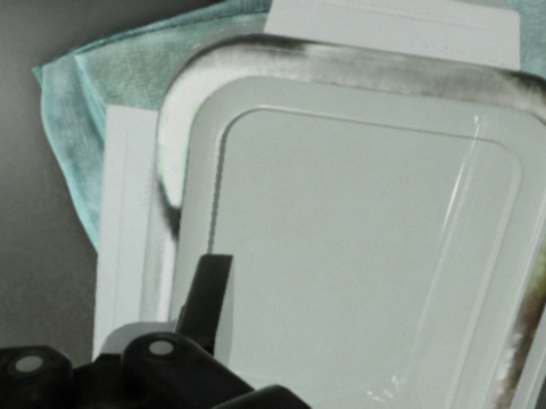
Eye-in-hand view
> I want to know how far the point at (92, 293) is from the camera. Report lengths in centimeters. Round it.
I'd say 34 cm.
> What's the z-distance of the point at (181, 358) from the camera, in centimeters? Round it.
Around 11 cm.
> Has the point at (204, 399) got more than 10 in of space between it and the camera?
No.
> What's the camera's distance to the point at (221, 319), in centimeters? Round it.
Roughly 13 cm from the viewpoint.
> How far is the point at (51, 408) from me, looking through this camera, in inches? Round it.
I'd estimate 4 in.
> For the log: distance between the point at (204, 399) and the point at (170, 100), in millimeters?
Best guess: 124 mm.
